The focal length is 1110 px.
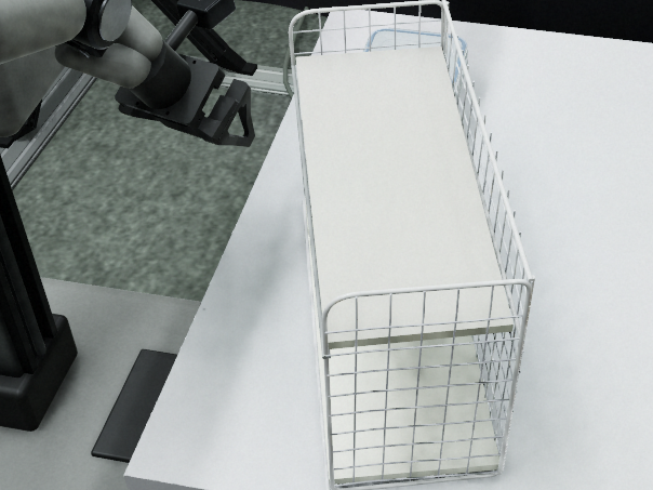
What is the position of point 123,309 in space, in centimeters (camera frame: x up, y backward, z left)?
(-10.2, -175.4, 31.8)

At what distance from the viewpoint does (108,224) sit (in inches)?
86.14

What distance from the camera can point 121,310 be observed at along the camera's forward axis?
1.753 m

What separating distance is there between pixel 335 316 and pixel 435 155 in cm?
21.6

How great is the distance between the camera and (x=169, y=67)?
104.5cm

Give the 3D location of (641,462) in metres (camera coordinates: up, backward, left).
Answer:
(-0.197, -0.990, -0.285)

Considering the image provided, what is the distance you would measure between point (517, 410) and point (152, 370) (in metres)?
0.753

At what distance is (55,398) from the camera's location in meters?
1.630

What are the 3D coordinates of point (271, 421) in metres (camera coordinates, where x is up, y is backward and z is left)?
(-0.166, -1.044, 0.051)

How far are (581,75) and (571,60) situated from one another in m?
0.035

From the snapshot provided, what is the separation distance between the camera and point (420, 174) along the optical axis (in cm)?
99.1

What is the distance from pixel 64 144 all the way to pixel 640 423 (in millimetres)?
1644

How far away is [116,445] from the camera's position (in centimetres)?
155.4

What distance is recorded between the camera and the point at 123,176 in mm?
2292

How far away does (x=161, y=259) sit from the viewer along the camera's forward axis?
2110mm

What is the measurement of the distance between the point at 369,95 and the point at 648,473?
439 mm

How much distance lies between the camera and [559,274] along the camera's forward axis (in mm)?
1168
